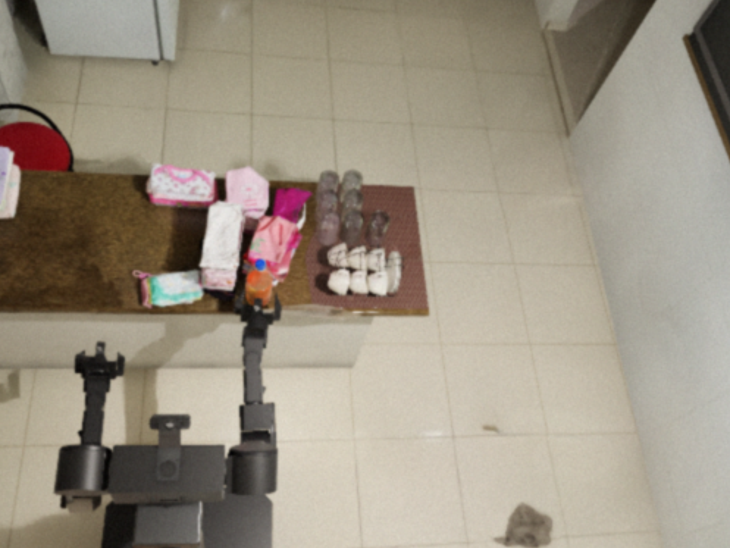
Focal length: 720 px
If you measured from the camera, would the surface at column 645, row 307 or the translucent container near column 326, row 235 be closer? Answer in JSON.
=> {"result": "translucent container near column 326, row 235"}
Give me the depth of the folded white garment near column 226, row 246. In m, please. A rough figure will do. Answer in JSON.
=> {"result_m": 2.2}
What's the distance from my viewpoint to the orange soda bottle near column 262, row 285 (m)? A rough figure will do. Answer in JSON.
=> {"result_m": 2.2}
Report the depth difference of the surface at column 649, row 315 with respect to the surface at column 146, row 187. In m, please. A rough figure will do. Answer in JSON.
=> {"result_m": 0.8}
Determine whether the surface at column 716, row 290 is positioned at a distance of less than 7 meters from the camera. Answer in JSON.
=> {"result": true}
